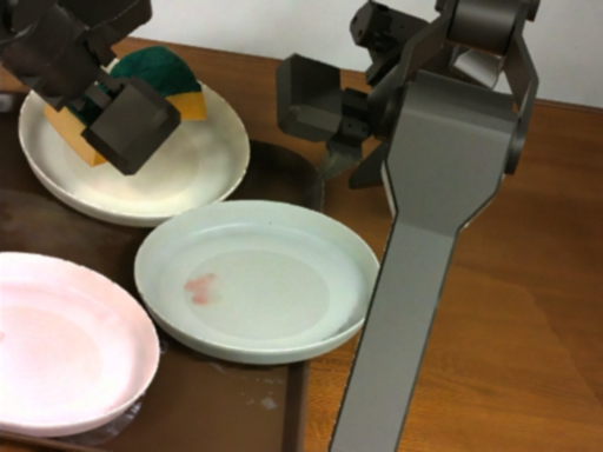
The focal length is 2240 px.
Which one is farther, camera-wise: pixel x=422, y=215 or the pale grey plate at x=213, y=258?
The pale grey plate at x=213, y=258
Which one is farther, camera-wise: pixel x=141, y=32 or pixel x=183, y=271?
Pixel x=141, y=32
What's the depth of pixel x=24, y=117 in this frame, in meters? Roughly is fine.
~1.8 metres
